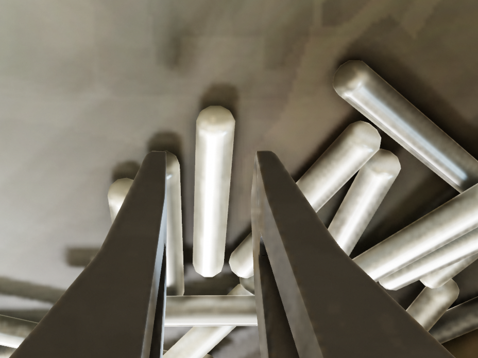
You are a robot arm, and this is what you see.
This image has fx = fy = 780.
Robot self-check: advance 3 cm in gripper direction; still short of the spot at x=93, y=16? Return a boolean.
False
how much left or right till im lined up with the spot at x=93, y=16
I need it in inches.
Seen from the wrist camera, the spot at x=93, y=16 is offset from the fingertips by 0.8 in to the left.
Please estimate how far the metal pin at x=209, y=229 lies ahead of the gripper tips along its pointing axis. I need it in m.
The approach-axis offset between the TCP and the metal pin at x=209, y=229 is 0.012 m.
